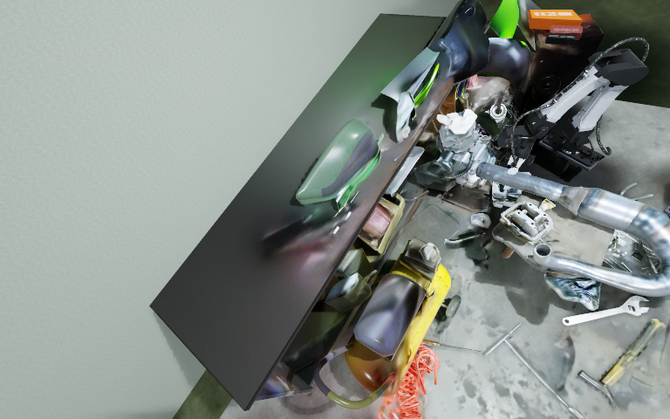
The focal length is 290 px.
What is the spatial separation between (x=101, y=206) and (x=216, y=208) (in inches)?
13.86

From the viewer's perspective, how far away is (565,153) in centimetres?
117.7

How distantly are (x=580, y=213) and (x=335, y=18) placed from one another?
1129mm

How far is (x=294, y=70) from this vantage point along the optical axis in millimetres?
1119

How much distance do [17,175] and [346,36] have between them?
120.1cm

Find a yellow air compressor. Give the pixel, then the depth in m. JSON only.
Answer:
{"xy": [375, 361], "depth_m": 0.953}

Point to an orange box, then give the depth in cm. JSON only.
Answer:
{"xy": [563, 17], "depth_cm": 114.3}

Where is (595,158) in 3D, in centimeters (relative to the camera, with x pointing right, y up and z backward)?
(100.6, 19.7, -112.6)

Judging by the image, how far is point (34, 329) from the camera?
756 millimetres

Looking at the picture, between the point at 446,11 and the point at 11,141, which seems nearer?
the point at 11,141

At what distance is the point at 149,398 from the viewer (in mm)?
1162

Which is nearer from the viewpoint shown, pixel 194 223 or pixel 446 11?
pixel 194 223

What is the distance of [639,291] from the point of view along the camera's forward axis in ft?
2.535

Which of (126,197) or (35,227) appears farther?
(126,197)

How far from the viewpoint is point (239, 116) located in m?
1.003

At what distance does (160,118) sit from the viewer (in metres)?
0.804

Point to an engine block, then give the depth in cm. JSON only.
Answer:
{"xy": [434, 173], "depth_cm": 126.7}

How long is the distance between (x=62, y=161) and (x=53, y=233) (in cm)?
18.2

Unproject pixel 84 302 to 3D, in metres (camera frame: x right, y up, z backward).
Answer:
(-0.712, -0.264, -0.828)

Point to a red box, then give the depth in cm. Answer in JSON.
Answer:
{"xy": [578, 33], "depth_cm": 110.8}

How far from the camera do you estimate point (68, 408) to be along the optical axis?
910mm
